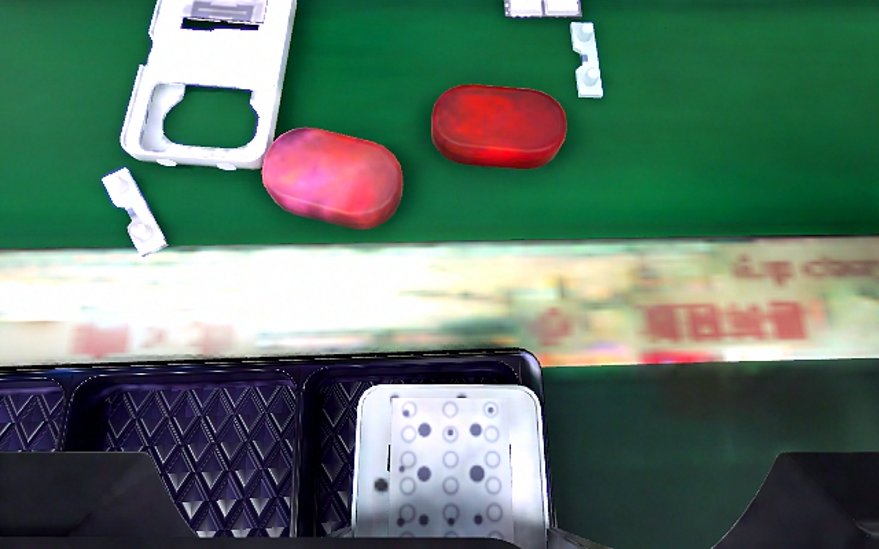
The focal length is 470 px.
Euclidean distance to the small white notched bar seen at (144, 224) from fingertips: 6.6 inches.
Euclidean distance to the pink rounded block seen at (359, 174) from fingertips: 5.4 inches.
